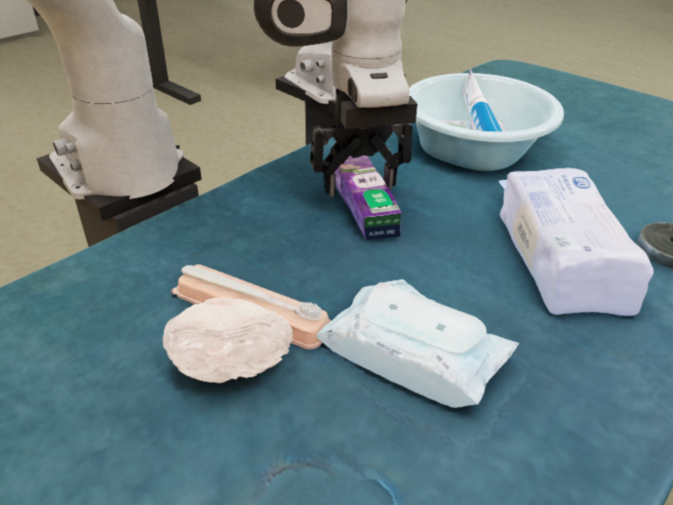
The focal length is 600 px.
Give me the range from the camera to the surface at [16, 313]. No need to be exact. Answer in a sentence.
Looking through the camera, the surface at [16, 313] is about 70 centimetres away.
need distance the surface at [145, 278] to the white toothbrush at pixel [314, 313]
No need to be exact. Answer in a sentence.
The surface at [145, 278] and the white toothbrush at pixel [314, 313] sit about 24 centimetres from each other.
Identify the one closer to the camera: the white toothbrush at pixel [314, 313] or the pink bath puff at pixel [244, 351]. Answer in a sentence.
Comparing the white toothbrush at pixel [314, 313] and the pink bath puff at pixel [244, 351], the smaller distance from the camera belongs to the pink bath puff.
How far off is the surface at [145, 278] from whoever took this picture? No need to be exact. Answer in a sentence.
The distance between the lens and the surface at [145, 278] is 76 centimetres.
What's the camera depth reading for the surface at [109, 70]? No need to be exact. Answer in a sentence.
The z-distance from the camera to the surface at [109, 70] is 78 centimetres.
